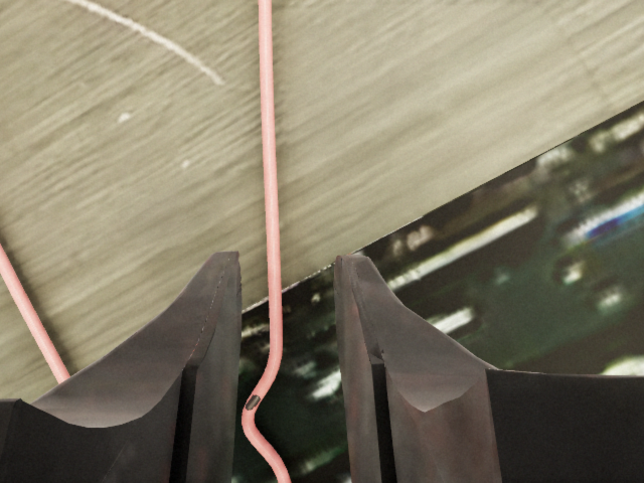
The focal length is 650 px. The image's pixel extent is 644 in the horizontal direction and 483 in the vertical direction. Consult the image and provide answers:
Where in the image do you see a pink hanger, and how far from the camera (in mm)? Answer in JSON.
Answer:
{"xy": [275, 235], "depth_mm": 182}

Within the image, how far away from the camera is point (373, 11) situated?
180 mm

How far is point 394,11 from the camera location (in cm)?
18.0

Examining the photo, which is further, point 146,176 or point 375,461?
point 146,176

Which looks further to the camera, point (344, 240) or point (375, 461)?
point (344, 240)

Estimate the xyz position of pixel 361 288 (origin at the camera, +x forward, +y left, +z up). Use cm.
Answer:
(12.2, -0.7, -0.9)

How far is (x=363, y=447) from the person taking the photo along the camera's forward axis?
0.321ft

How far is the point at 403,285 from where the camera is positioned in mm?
183

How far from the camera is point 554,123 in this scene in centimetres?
17.8

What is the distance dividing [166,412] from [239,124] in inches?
4.95

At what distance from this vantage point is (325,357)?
7.37 inches

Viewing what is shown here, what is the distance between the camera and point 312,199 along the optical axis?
186 mm

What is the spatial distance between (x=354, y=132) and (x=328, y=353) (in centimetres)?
6.4

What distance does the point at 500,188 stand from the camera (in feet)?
0.58

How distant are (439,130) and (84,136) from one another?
10.4 cm

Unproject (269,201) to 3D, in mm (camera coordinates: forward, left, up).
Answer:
(181, 15, 11)

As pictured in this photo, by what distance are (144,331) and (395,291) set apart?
100mm
